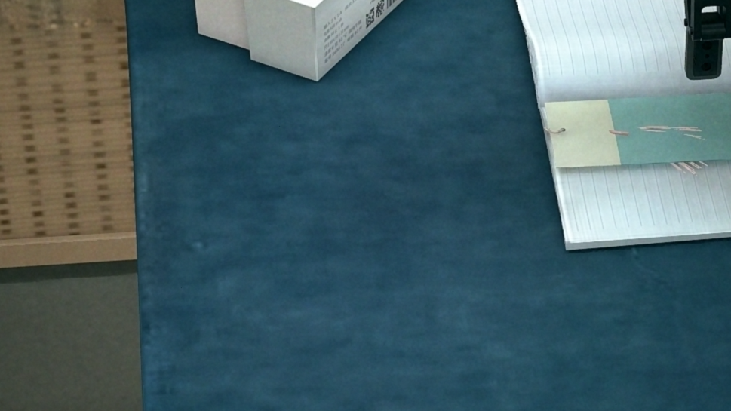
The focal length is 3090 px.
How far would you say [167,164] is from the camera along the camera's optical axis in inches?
79.19

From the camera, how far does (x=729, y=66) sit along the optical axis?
2.040 m

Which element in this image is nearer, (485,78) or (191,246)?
(191,246)

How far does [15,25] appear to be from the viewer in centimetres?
287.7

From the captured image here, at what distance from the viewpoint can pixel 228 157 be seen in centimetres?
201.4

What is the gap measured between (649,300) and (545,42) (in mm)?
245

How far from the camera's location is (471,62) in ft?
6.838

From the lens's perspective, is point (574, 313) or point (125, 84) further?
point (125, 84)

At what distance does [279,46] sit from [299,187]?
13.0 cm

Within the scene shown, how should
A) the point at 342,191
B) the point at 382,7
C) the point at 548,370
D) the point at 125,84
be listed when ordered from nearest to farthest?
1. the point at 548,370
2. the point at 342,191
3. the point at 382,7
4. the point at 125,84

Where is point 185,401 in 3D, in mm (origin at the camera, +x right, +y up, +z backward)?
(-107, -116, -1830)

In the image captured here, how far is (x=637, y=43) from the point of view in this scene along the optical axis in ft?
6.735

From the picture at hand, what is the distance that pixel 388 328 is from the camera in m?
1.873

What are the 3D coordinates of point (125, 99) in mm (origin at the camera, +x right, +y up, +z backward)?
(-228, 101, -2939)

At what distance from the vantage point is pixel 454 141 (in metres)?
2.016

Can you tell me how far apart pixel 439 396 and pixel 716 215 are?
235 mm

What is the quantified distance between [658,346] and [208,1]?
439 mm
